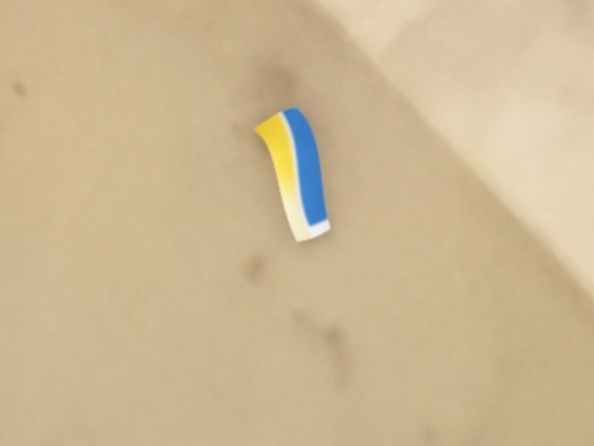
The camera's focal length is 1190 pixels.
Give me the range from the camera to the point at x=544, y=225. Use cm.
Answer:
49.7 centimeters.
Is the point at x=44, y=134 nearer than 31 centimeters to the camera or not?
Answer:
Nope.
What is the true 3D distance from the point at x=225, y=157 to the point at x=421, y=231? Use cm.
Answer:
8.7 centimeters.
